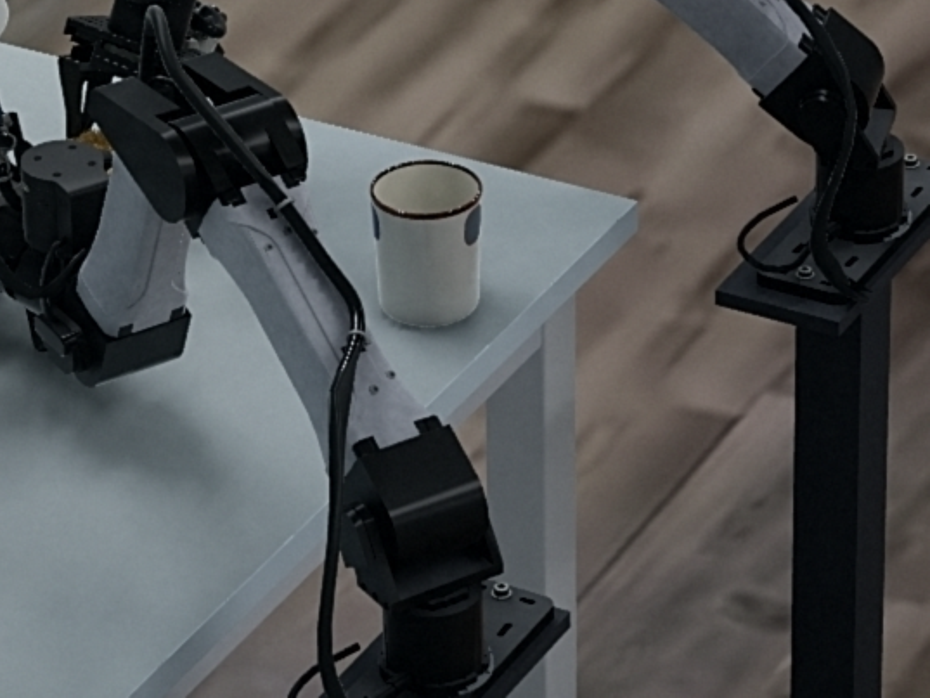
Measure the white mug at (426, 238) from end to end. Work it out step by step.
Actual size ≈ 11.8 cm
Opposite edges: (426, 159), (426, 326)
Size in the image = 326 − 159 = 167 px
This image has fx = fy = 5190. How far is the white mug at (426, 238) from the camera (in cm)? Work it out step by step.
Distance from the camera = focal length × actual size ÷ size in the image = 5190 × 11.8 ÷ 167 = 366.7 cm
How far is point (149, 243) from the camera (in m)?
3.39
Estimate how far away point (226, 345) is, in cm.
361.0
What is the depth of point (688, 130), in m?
5.42
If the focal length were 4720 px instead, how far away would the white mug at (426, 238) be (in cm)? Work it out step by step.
Distance from the camera = focal length × actual size ÷ size in the image = 4720 × 11.8 ÷ 167 = 333.5 cm
